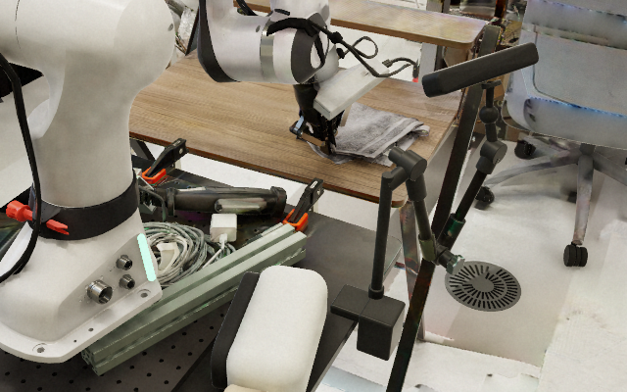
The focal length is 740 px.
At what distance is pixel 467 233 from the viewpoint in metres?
2.315

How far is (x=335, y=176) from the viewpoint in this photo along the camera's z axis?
1270 mm

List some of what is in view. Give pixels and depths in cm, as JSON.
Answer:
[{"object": "white rounded block", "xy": [288, 315], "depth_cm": 85.9}, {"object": "white charger", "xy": [219, 225], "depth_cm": 106.5}]

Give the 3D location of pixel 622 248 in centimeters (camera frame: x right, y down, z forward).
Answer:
(95.4, 16.2, 227.3)

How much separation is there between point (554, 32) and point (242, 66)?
1257mm

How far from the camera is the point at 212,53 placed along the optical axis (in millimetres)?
1054

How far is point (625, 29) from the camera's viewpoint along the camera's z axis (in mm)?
1896

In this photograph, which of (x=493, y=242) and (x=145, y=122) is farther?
(x=493, y=242)

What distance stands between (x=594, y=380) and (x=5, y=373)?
1450 mm

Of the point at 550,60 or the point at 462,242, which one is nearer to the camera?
the point at 550,60

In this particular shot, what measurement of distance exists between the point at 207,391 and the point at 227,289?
0.152 m

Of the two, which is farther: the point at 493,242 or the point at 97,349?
the point at 493,242

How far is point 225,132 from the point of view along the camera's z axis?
138.6 centimetres

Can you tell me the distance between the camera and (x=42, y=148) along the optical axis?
2.519ft

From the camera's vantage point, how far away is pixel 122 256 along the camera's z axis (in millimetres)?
849

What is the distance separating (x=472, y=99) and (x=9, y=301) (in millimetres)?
1023

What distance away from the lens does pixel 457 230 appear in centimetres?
101.4

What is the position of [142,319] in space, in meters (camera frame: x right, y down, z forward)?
(-0.208, 0.151, 0.898)
